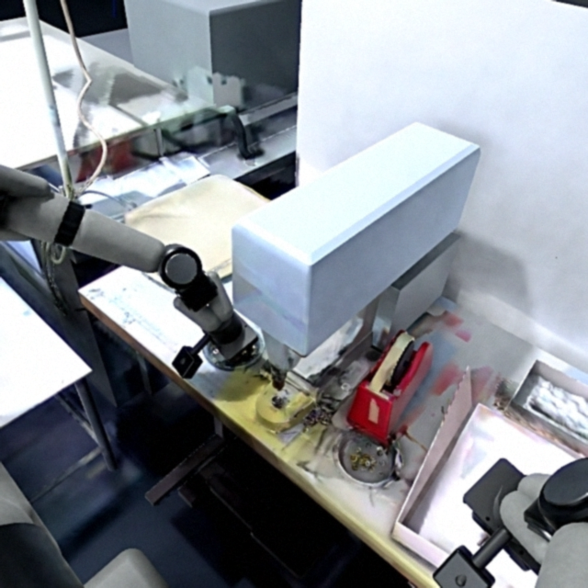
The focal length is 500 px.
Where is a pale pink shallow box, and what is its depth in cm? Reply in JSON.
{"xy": [462, 402], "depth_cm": 84.6}
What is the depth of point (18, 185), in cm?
62.0
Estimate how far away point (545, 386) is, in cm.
89.2
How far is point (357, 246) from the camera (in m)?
0.61
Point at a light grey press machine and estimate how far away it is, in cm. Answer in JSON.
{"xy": [333, 314], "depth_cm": 65.0}
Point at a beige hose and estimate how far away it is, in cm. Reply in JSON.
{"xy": [100, 166], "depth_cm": 111.1}
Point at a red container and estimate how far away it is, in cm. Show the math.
Location: (398, 386)
Edge pixels: (363, 426), (414, 345)
Span in the image = √((414 - 363)² + (426 - 345)²) = 96 px
Physical span ≈ 16.2 cm
Depth = focal length · physical span / span in the image = 500 · 16.2 / 96 = 84.4 cm
